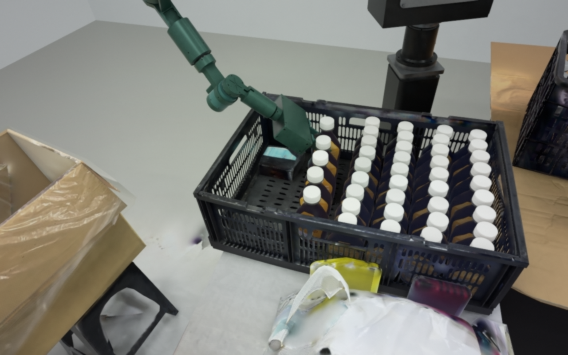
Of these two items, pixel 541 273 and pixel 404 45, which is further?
pixel 404 45

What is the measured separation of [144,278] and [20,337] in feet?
1.469

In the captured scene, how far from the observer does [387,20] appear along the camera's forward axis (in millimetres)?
1028

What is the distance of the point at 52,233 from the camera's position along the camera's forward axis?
3.248 feet

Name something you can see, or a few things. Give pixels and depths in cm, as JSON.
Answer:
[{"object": "black plastic stool", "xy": [92, 322], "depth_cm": 124.7}, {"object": "black crate", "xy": [554, 163], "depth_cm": 96.6}]

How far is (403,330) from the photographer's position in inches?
22.93

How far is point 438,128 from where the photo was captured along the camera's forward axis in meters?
0.887

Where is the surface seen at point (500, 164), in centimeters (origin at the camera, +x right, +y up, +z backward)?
(48.0, 2.9, -79.0)

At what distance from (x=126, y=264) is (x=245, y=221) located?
0.778 metres

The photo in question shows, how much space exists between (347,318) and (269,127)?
0.628 m

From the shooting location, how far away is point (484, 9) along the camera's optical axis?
3.408ft

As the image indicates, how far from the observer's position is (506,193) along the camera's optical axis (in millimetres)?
708

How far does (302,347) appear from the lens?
2.191 ft

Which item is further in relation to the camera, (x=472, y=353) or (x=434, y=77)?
(x=434, y=77)

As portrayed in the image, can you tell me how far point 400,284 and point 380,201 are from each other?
0.600 feet

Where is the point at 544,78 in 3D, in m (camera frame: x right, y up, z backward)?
(0.747, 0.284, -1.020)

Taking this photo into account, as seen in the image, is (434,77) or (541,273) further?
(434,77)

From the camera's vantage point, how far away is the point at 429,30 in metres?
1.095
